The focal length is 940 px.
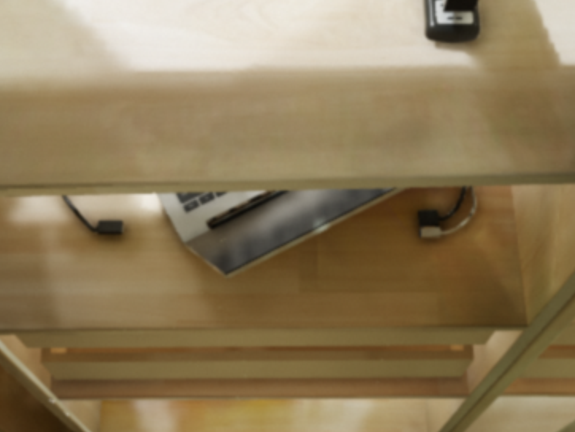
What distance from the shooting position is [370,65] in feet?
2.261

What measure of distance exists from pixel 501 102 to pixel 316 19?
148 mm

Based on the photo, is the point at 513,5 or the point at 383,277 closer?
the point at 513,5

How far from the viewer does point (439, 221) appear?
1012 mm

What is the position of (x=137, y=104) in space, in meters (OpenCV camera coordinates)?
(-0.108, -0.081, 0.675)

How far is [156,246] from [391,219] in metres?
0.254

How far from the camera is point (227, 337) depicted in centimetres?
106.3

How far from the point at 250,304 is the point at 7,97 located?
15.11 inches

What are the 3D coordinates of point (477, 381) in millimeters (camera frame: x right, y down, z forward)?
(243, 213, 1209)

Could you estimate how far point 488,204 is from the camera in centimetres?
102.1

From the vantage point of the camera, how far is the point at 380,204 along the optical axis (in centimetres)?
102.0

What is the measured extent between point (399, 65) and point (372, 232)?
342 millimetres

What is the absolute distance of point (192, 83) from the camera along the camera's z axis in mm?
682

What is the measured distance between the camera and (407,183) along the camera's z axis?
2.167 ft

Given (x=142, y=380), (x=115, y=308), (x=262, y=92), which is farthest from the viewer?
(x=142, y=380)

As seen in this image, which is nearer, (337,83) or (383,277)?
(337,83)

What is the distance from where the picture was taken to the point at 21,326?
0.961m
